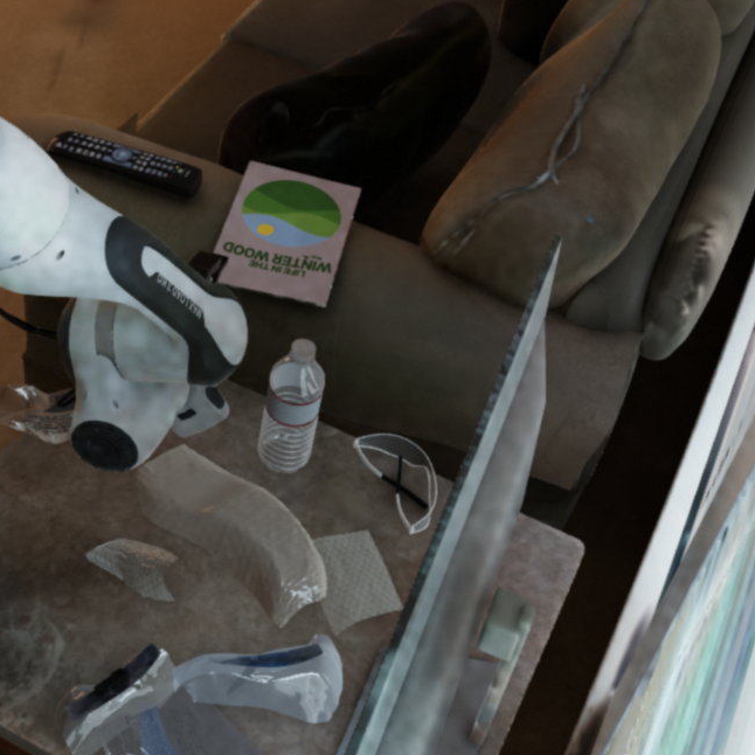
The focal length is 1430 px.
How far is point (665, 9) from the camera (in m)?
2.006
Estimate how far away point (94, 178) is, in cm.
185.7
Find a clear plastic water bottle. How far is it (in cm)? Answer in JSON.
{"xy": [298, 400], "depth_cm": 161.8}
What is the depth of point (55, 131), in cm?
192.5
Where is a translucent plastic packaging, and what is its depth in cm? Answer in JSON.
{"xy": [219, 508], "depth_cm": 161.0}
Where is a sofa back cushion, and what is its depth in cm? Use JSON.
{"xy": [581, 127], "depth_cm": 179.8}
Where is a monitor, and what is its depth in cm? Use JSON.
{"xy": [417, 691], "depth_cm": 115.9}
